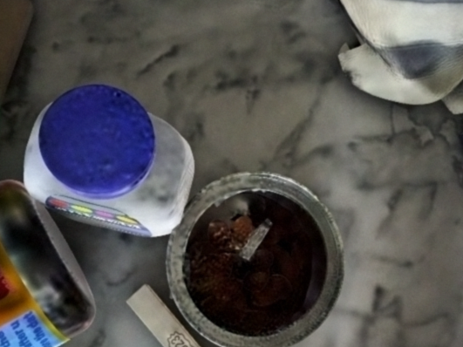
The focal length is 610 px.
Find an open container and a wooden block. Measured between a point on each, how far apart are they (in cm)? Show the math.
Open container: at (298, 327), depth ≈ 29.2 cm
Wooden block: at (153, 320), depth ≈ 30.9 cm
Offset in the image plane ≈ 7.3 cm
Depth offset = 30.9 − 29.2 = 1.7 cm
Distance = √(offset in the image plane² + depth offset²) = √(7.3² + 1.7²) = 7.5 cm
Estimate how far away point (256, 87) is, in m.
0.371
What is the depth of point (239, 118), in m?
0.365
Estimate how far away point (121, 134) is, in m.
0.214
